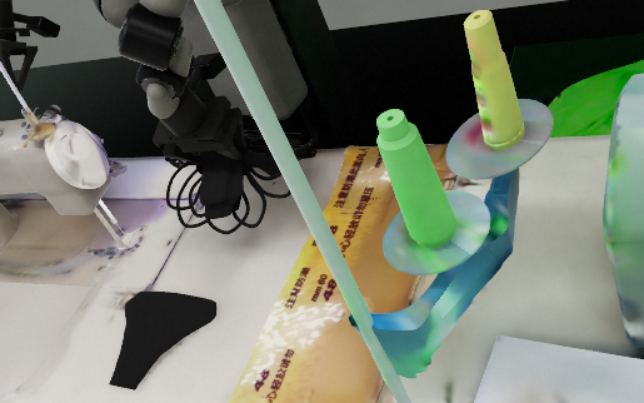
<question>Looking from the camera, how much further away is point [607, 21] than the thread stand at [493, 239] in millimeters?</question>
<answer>1692 millimeters</answer>
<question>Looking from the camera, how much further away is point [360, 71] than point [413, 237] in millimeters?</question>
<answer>1994 millimeters</answer>
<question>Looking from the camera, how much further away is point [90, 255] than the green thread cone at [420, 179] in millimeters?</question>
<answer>573 millimeters</answer>
